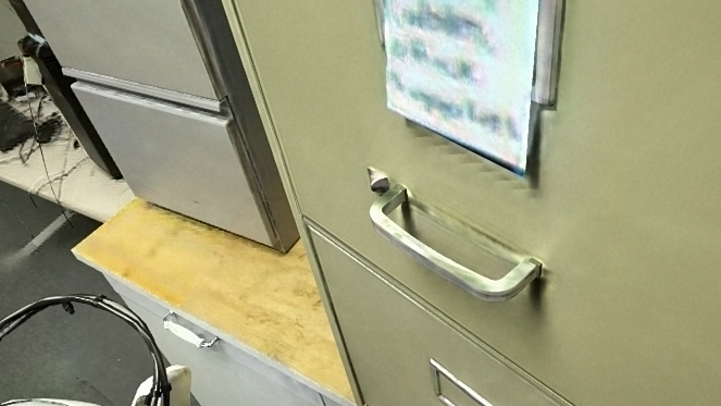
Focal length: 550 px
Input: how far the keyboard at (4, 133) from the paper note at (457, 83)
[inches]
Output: 84.8 inches.
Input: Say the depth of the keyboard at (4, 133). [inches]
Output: 76.7 inches.
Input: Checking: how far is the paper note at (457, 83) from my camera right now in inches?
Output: 8.6 inches.
